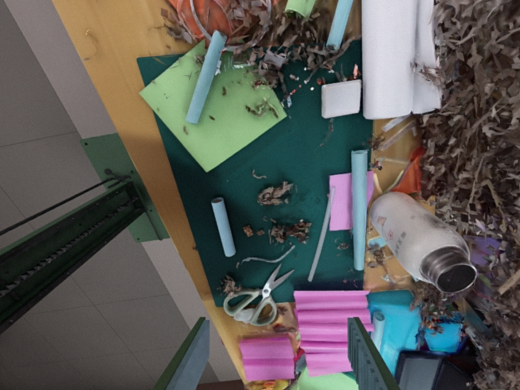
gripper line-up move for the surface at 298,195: right: 25 mm, up: 67 mm
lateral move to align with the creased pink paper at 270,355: left: 30 mm
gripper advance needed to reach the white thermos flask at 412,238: 108 mm
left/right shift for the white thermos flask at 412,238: right: 151 mm
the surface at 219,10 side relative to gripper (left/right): left
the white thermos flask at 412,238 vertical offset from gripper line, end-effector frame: up: 26 mm
